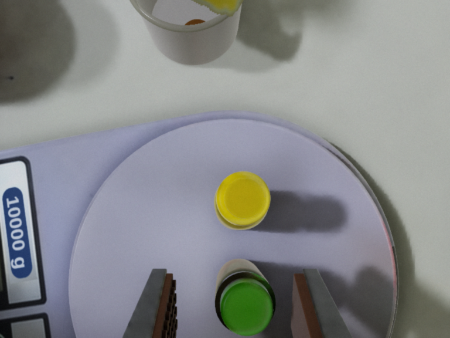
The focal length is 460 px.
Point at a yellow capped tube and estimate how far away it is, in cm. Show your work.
Position in the image: (245, 195)
Edge pixels: (235, 180), (253, 216)
Size in pixels = sqrt((253 - 235)^2 + (216 - 180)^2) = 40 px
Real size ≈ 1.2 cm
Distance from the camera = focal length * real size / size in pixels = 460 * 1.2 / 40 = 13.8 cm
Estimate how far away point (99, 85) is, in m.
0.252
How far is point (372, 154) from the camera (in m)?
0.248
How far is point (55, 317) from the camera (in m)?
0.216
